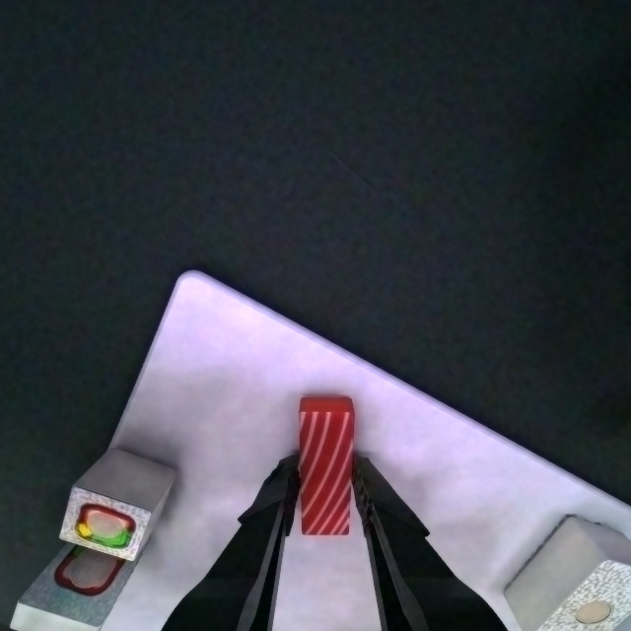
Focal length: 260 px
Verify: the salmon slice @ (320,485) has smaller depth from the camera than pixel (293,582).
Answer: yep
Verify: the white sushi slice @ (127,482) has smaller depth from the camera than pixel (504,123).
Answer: nope
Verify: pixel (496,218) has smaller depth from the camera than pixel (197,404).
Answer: yep
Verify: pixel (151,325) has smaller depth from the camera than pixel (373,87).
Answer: nope
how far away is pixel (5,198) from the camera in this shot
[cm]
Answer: 10.9 centimeters
